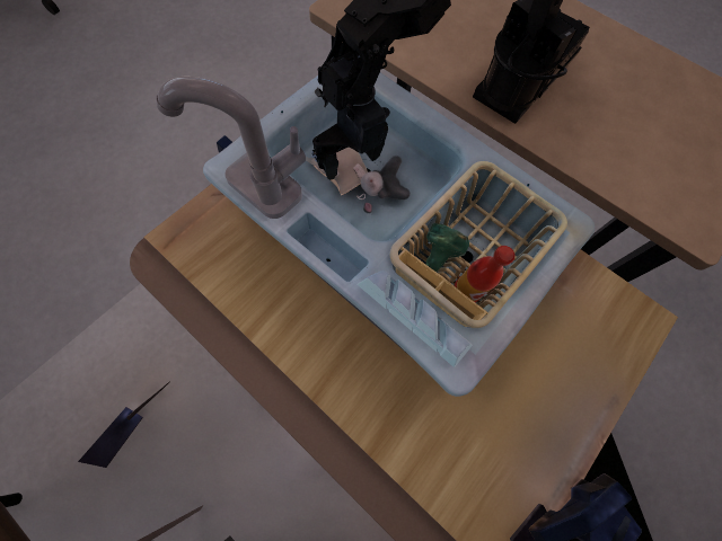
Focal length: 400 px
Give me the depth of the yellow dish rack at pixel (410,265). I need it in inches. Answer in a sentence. It's about 18.8 in away.
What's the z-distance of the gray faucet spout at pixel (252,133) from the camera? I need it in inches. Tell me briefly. Maybe 13.7 in.
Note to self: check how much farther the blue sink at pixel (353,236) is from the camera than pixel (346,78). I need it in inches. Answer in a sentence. The blue sink at pixel (353,236) is 3.1 in farther back.
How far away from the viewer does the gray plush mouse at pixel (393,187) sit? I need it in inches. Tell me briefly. 20.4 in.
